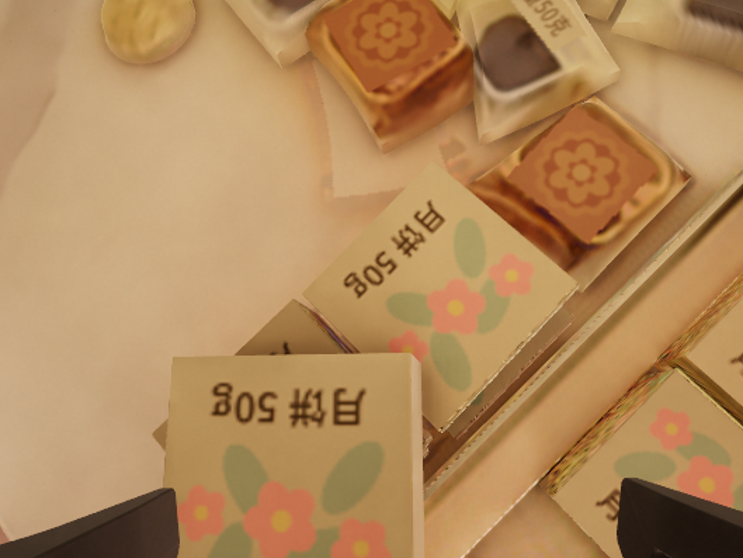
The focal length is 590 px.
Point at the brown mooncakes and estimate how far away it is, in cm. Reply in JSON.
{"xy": [396, 86], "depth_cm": 36.3}
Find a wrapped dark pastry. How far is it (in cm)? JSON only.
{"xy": [552, 62], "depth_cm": 35.3}
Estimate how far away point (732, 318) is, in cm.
28.6
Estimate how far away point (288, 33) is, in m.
0.392
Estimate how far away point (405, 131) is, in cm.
37.7
